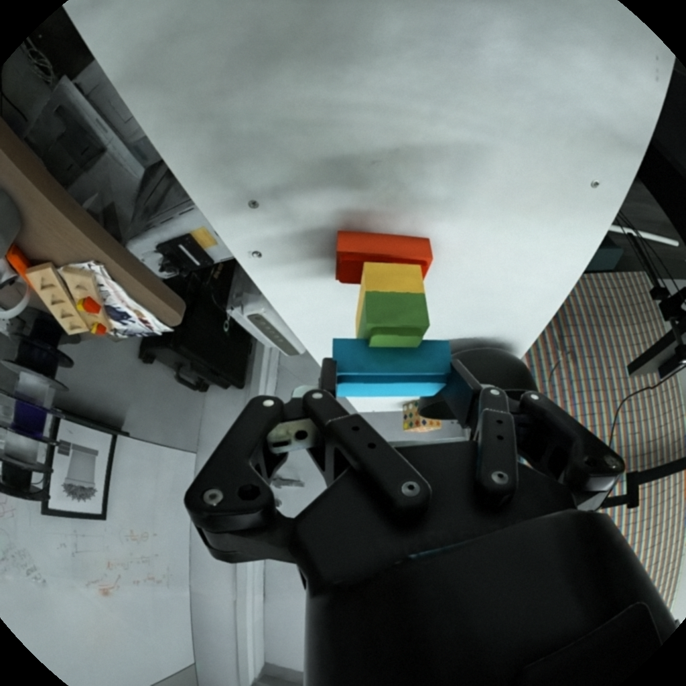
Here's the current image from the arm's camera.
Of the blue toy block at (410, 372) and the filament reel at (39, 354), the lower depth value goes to the blue toy block.
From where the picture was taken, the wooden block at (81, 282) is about 33 cm away.
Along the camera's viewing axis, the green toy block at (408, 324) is 14 cm out.
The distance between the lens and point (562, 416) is 10 cm.
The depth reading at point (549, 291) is 24 cm.
